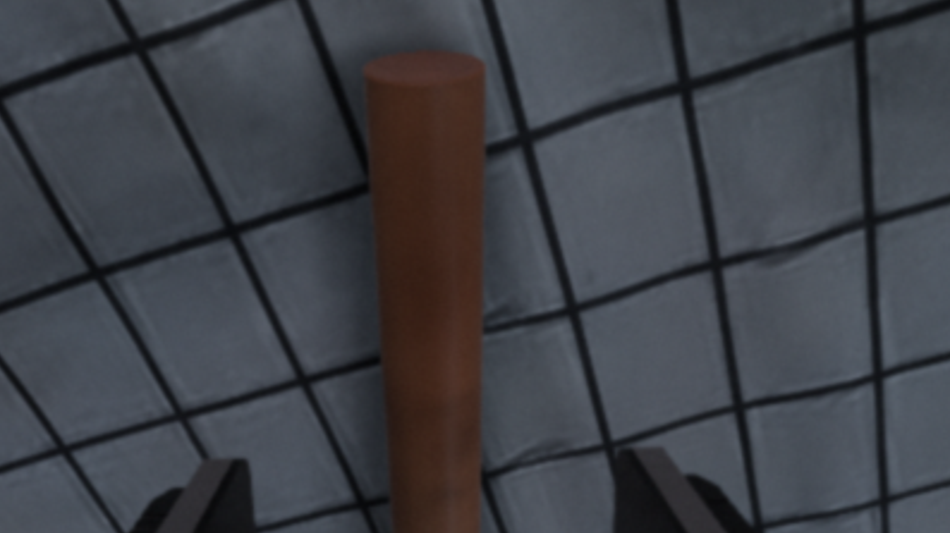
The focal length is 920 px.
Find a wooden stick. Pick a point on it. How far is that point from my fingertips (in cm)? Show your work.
Where the fingertips would meet: at (433, 508), depth ≈ 15.6 cm
Wooden stick: at (415, 185), depth ≈ 19.3 cm
Ahead = object depth - fingertip depth = 19.3 - 15.6 = 3.7 cm
Right of the fingertips ≈ -0.3 cm
Down from the fingertips ≈ -6.4 cm
Straight-line distance = sqrt(ahead^2 + right^2 + down^2) = sqrt(3.7^2 + (-0.3)^2 + (-6.4)^2) = 7.4 cm
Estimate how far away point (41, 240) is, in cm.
22.9
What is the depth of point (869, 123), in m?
0.213
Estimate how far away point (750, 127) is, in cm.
21.3
